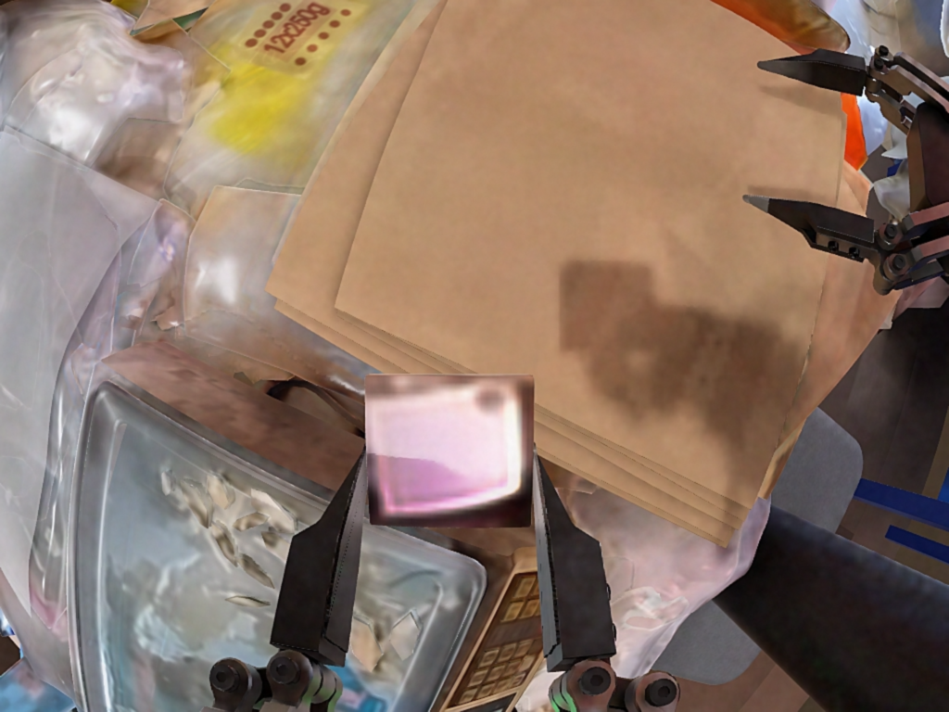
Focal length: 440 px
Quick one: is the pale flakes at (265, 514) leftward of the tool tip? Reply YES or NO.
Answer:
YES
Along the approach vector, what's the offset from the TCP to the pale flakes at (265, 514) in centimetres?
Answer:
1.4
